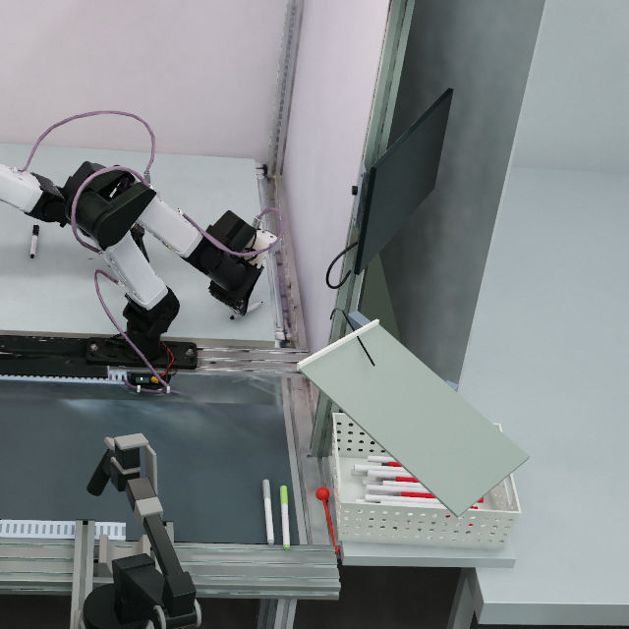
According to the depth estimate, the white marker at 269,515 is 2.3 m from the camera.
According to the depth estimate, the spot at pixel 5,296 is 2.7 m from the camera.
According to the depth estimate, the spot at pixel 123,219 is 2.3 m from the camera.
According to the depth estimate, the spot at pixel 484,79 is 2.3 m from the camera.
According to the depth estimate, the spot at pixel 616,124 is 3.4 m from the camera.
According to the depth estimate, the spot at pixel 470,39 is 2.4 m from the camera.
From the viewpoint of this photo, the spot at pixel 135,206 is 2.3 m away.
